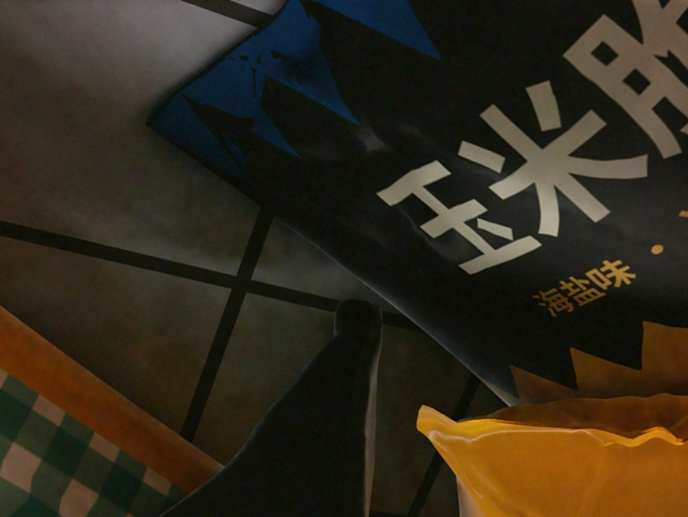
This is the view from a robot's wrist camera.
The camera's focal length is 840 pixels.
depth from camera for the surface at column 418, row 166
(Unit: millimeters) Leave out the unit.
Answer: 116
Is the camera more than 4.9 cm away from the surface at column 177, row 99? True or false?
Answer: true
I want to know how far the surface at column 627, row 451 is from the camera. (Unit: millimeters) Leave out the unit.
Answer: 116
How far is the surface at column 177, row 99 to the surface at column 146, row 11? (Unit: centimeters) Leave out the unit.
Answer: 1.2
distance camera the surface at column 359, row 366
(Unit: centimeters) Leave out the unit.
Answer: 9.8
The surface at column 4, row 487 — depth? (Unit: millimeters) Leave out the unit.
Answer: 88
